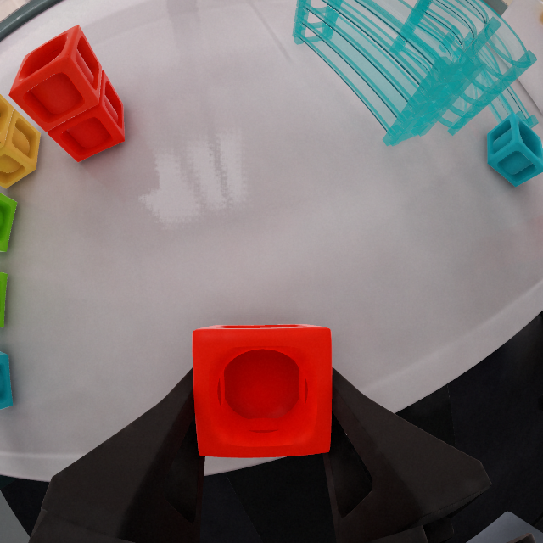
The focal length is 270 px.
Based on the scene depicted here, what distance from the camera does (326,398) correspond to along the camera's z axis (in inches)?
3.10

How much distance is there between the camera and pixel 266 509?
50.7 cm

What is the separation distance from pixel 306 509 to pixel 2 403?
708 millimetres

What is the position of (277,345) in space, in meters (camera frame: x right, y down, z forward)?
(0.002, 0.023, 0.081)

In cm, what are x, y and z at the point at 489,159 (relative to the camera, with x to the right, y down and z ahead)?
(20.0, -10.2, 18.0)

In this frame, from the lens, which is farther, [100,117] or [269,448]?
[100,117]

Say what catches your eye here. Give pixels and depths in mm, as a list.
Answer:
- blue cube (512, 154): 160 mm
- orange-red cube (292, 385): 99 mm
- yellow cube (26, 146): 149 mm

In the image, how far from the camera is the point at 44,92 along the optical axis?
0.306 feet

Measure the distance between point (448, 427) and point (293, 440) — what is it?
30.59 inches

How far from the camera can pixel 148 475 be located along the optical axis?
40 millimetres

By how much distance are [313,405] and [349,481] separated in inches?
1.33

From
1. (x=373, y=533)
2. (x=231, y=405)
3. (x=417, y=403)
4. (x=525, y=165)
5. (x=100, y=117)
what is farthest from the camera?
(x=417, y=403)

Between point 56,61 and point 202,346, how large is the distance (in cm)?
16.0

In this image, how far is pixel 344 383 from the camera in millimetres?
81

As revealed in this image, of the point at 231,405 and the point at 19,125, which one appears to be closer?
the point at 231,405

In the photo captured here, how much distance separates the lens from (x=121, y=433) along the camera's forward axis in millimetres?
50

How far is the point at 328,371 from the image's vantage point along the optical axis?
80 millimetres

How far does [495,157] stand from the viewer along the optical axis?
17.2cm
